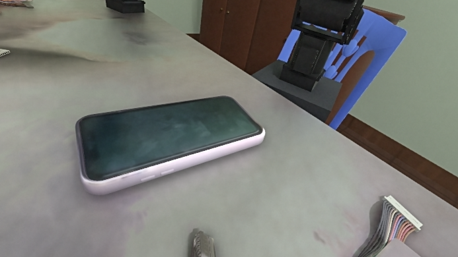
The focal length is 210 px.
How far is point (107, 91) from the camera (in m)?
0.24
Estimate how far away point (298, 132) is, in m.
0.25
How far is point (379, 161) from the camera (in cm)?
23.5
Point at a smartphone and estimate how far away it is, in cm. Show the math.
Position in the image: (149, 130)
Opposite edges: (78, 160), (243, 107)
Span in the image = √((243 − 78)² + (160 − 107)²) = 173 px
True span ≈ 15.5 cm
Distance = focal length × true span / span in the image = 210 × 15.5 / 173 = 18.8 cm
